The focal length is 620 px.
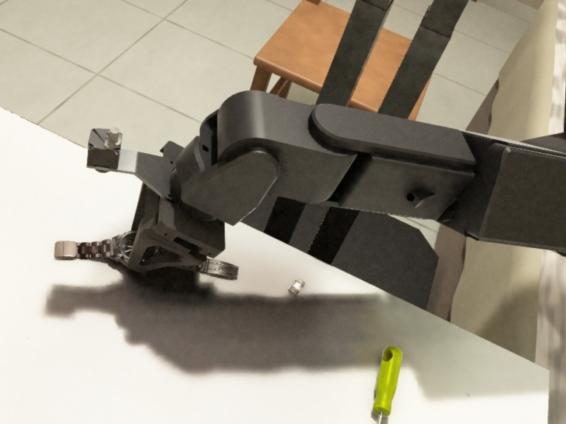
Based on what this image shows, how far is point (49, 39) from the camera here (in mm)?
2025

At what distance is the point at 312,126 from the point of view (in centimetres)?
49.0

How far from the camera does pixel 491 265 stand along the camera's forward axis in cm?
108.3

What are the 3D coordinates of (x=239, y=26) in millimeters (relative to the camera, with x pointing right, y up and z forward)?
(-170, 716, 2404)

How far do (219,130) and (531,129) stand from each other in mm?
941

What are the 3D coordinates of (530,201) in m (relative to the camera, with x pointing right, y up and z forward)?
(0.207, 0.009, 0.535)

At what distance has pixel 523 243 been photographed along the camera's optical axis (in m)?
0.546

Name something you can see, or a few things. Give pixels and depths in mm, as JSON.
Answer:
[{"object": "green handled screwdriver", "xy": [385, 404], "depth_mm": 558}, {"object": "silver wristwatch", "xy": [116, 249], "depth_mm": 592}]

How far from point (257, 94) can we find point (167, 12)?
78.56 inches

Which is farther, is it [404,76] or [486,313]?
[486,313]

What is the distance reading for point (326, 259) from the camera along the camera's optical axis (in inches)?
47.31

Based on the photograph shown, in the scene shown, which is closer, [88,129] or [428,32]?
[428,32]

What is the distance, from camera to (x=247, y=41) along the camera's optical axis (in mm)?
2349

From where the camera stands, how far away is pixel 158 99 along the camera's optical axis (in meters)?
1.968

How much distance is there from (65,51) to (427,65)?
1474 millimetres

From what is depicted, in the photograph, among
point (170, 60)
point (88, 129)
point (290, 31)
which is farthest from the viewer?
point (170, 60)

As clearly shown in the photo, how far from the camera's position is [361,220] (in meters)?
1.485

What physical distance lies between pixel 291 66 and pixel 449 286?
2.000 ft
